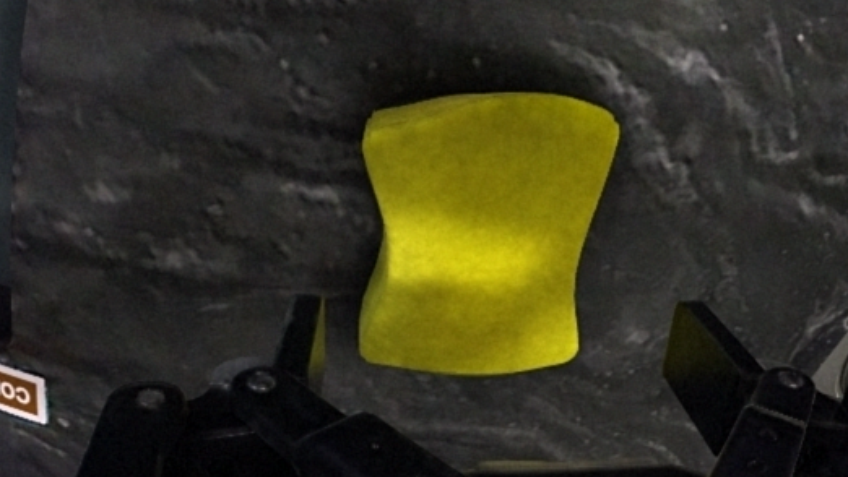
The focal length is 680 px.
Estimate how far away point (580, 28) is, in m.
0.20
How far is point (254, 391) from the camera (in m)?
0.11
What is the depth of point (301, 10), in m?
0.19
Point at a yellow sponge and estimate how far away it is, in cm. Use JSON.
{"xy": [497, 182], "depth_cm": 19.6}
